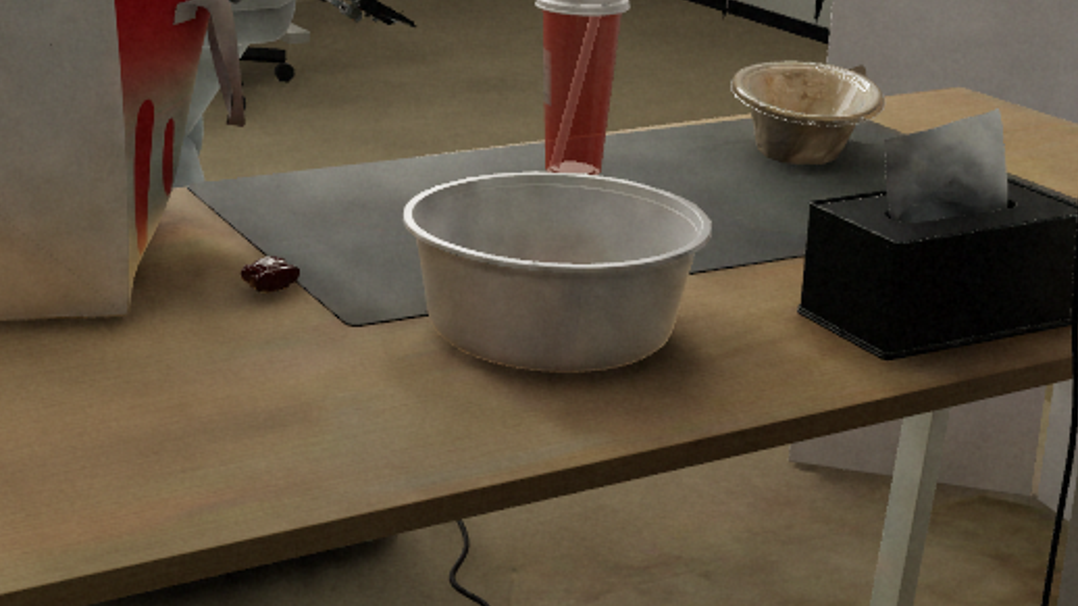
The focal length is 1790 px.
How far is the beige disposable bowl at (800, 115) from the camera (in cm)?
180.4
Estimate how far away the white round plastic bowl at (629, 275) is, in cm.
135.6
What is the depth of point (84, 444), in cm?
121.3
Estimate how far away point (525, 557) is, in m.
2.555
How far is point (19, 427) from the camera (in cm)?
123.6
